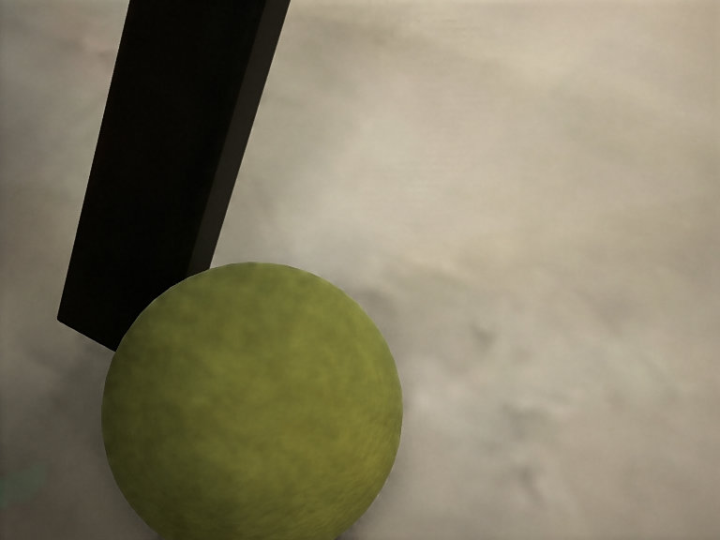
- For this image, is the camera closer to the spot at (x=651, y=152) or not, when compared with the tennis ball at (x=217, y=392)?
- No
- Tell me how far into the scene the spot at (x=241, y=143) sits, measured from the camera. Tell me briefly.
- I'd say 19.5 centimetres.
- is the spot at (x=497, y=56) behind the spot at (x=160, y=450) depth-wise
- Yes
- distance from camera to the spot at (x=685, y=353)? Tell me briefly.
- The spot at (x=685, y=353) sits about 24.3 centimetres away.
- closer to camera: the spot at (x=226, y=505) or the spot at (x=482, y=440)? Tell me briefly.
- The spot at (x=226, y=505) is in front.
